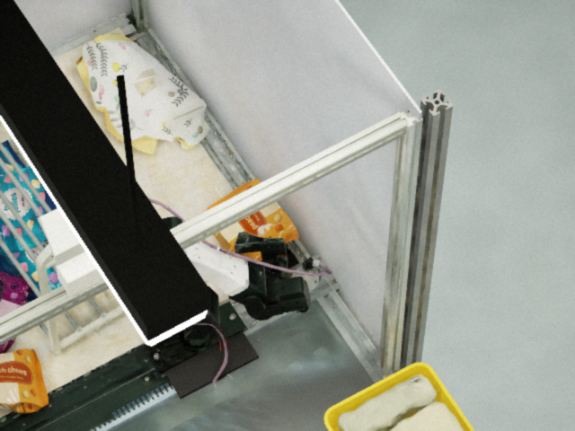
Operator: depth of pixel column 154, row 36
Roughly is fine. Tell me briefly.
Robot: Pixel column 154, row 36 appears at a camera distance of 4.9 m.
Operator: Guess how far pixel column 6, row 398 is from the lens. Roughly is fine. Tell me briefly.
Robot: The camera sees pixel column 6, row 398 at a depth of 4.3 m.
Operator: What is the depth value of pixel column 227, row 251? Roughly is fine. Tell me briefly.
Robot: Pixel column 227, row 251 has a depth from the camera of 4.2 m.
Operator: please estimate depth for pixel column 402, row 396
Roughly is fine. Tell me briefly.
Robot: From where the picture was taken, pixel column 402, row 396 is about 4.3 m away.
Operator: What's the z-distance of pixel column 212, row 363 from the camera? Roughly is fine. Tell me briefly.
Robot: The camera is separated from pixel column 212, row 363 by 4.4 m.
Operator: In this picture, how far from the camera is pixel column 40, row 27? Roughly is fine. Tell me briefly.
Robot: Pixel column 40, row 27 appears at a camera distance of 4.8 m.
